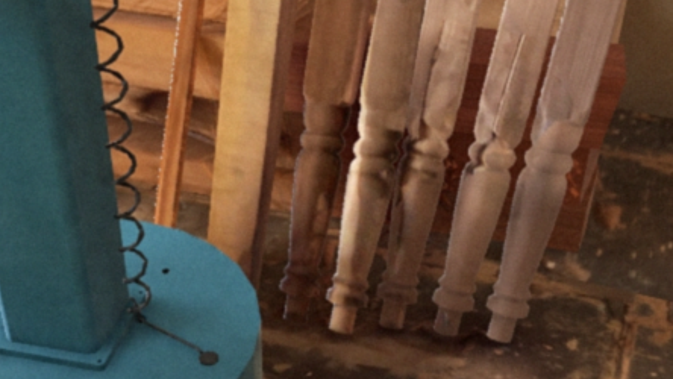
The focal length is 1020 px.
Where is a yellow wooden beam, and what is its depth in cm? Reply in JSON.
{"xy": [261, 12], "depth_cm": 179.4}
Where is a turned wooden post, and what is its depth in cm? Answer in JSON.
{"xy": [390, 112], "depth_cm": 179.0}
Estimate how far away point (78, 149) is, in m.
1.262
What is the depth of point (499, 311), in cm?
184.7
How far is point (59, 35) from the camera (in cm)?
116.8
